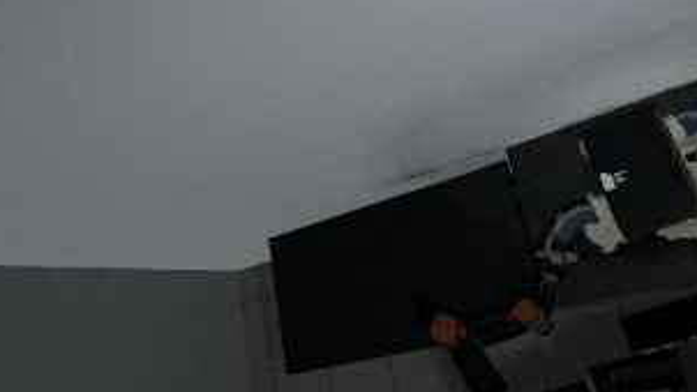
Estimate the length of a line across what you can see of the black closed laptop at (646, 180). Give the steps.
Physical size: about 39.8 cm
Edge pixels: (618, 115), (666, 228)
Apparent size = sqrt((666 - 618)^2 + (228 - 115)^2) = 123 px
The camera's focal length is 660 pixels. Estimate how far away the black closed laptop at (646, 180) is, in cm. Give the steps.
Depth = focal length * physical size / apparent size = 660 * 39.8 / 123 = 213.6 cm
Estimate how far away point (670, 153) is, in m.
2.125
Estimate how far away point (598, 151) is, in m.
2.258
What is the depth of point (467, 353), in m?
1.977
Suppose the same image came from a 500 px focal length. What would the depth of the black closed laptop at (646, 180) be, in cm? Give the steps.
Depth = focal length * physical size / apparent size = 500 * 39.8 / 123 = 161.8 cm
